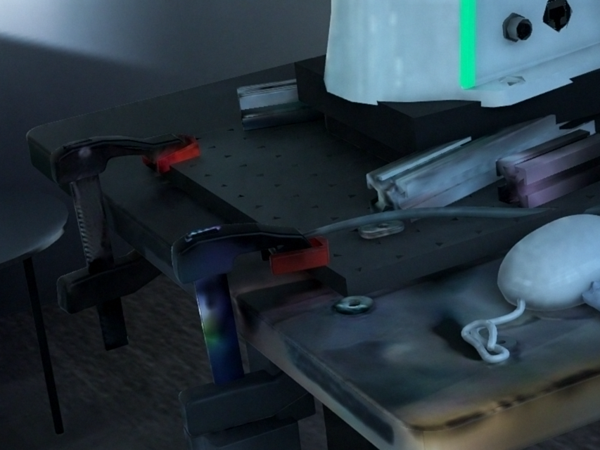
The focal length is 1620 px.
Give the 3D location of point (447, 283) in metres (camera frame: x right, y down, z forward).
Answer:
(0.079, 0.031, 0.871)

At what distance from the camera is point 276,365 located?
89.9 centimetres

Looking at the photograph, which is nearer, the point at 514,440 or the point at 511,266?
the point at 514,440

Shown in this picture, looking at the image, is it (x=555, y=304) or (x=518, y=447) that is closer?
(x=518, y=447)

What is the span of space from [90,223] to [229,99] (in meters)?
0.22

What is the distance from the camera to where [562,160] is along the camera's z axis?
3.041 ft

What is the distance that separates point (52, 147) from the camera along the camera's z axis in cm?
118.2

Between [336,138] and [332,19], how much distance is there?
9.1 centimetres

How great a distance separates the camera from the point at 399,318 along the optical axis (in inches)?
32.92

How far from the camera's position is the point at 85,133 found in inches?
47.42

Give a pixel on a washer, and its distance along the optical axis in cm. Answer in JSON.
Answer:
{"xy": [348, 301], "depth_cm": 85.7}

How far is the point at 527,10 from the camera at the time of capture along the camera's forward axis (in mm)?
992

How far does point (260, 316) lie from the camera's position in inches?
33.88

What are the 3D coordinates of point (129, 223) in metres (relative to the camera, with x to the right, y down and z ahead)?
(-0.109, -0.001, 1.034)

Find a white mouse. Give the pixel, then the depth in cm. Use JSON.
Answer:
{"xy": [533, 280], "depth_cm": 81.7}

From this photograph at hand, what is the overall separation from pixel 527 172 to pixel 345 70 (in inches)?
6.12

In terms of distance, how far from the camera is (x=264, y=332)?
2.820 ft

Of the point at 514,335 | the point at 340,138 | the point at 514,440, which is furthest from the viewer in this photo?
the point at 340,138

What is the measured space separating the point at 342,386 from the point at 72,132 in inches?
19.37
